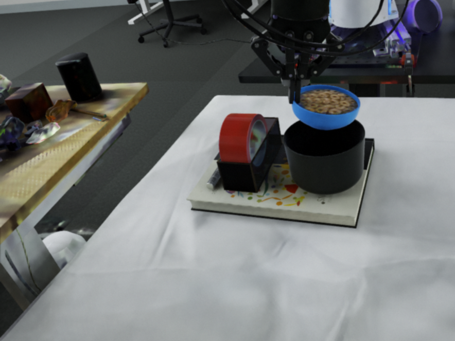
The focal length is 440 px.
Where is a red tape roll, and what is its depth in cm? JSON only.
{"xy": [238, 144], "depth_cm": 67.9}
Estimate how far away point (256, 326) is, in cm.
54.3
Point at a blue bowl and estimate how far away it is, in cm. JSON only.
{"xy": [334, 104], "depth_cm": 63.8}
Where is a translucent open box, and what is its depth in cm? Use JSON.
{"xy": [237, 176], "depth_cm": 70.9}
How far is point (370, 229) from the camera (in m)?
0.648
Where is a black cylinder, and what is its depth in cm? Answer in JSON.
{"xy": [74, 69], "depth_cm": 100.6}
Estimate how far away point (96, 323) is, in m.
0.587
